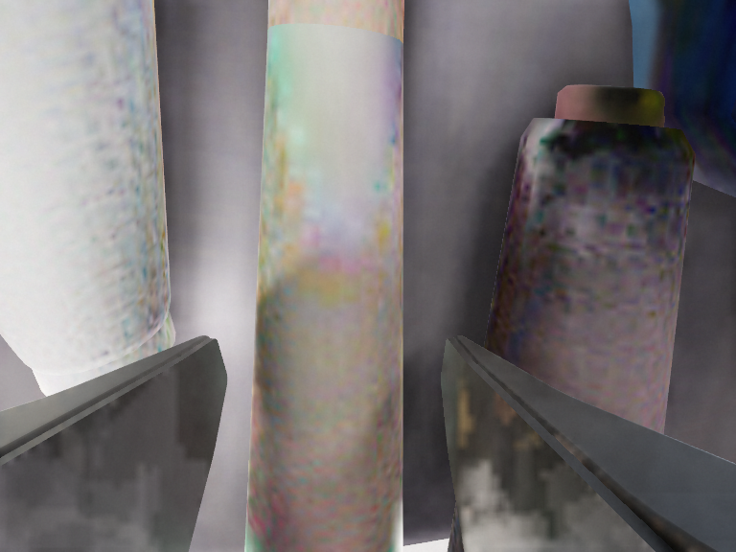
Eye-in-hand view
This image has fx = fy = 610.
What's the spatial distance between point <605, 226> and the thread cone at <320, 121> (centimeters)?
approx. 4.1 cm
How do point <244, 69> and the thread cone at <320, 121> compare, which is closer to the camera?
the thread cone at <320, 121>
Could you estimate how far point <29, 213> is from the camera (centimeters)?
approx. 8.4 cm
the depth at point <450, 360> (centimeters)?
approx. 9.1 cm
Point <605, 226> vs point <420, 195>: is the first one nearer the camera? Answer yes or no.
yes
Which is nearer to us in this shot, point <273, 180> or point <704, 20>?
point <704, 20>
